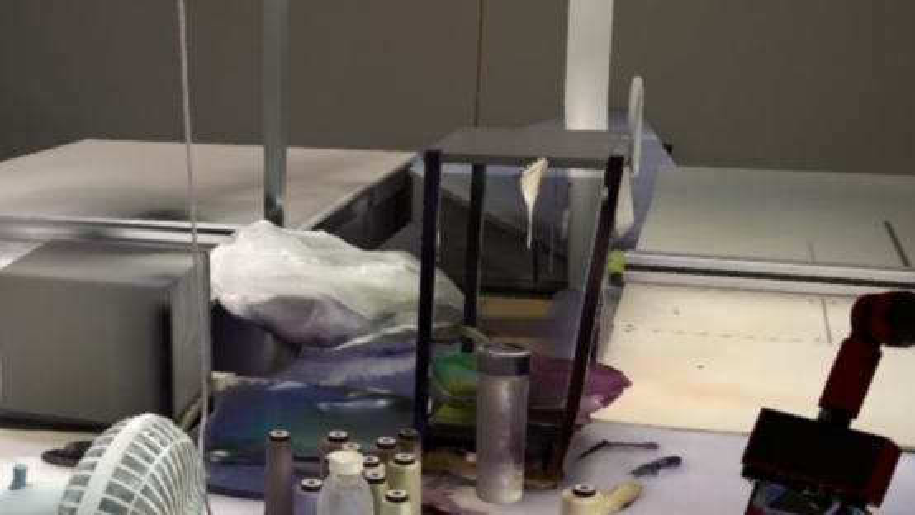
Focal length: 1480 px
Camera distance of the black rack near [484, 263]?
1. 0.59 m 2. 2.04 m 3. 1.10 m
2
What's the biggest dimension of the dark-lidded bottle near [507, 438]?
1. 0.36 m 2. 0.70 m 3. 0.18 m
3
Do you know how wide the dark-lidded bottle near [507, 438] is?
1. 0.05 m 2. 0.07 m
2
